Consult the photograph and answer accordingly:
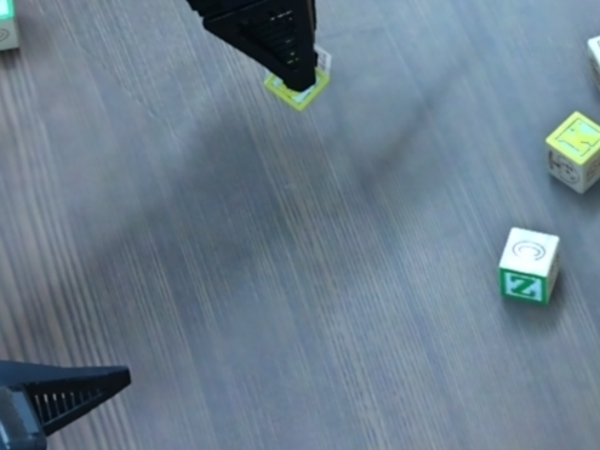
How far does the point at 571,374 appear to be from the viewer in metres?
2.134

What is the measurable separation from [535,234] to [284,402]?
0.591ft

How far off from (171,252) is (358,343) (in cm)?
13.4

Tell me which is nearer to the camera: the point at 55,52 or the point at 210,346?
the point at 210,346

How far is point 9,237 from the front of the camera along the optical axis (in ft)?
7.293

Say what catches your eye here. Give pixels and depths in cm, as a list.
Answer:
- alphabet block [569, 151]: 219.2 cm

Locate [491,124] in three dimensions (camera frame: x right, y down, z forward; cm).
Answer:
(11.9, -6.2, 224.7)

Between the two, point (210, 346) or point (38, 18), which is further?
point (38, 18)

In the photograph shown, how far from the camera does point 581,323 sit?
2155 millimetres

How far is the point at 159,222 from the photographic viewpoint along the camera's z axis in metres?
2.221

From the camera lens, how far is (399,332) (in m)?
2.160

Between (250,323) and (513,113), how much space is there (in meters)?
0.221

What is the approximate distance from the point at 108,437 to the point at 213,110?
24.6 cm

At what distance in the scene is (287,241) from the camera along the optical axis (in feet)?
7.236

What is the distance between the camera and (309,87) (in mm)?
2212

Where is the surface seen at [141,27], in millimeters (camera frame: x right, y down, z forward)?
(-101, -126, 2313)

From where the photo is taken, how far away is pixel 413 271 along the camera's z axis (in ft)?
7.172
